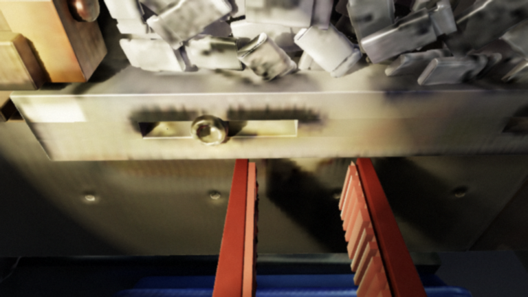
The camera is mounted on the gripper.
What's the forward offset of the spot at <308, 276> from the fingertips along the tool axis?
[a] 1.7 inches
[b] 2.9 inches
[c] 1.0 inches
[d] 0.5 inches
b
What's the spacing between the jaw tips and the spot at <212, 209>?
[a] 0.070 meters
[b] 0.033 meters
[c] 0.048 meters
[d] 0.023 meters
c
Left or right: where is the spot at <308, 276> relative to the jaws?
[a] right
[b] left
a
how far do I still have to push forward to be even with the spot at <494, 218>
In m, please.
0.016 meters
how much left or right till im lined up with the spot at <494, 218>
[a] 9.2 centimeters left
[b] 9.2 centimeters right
b
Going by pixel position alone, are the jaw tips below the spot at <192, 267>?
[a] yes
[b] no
b
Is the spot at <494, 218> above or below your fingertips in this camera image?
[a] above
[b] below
b
